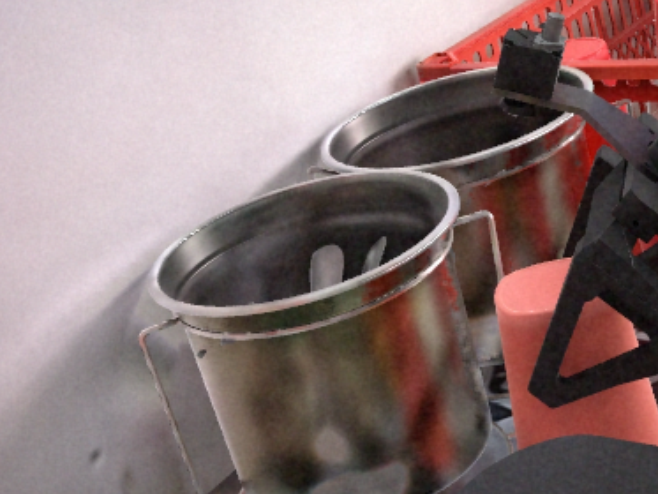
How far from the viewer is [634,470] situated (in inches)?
11.51

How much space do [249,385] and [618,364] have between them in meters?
0.189

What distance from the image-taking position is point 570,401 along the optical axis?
0.674 metres

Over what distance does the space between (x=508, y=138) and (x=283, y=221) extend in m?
0.188

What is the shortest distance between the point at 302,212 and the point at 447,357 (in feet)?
0.451

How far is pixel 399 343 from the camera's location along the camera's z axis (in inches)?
29.50

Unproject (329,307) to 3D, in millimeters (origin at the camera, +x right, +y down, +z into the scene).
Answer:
(0, 28, 728)

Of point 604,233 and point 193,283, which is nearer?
point 604,233

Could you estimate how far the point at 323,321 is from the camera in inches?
28.77

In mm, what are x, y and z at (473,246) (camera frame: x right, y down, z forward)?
(79, 0, 866)

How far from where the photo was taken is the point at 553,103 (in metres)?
0.659

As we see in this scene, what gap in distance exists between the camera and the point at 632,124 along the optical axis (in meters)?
0.680

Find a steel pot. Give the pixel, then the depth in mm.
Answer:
[397, 404], 757 mm

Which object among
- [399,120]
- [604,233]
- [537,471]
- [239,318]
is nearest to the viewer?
[537,471]

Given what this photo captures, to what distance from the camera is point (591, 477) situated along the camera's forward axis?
0.975 feet

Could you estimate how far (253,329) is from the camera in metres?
0.737

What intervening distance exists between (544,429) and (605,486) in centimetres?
41.4

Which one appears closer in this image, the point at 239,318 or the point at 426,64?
the point at 239,318
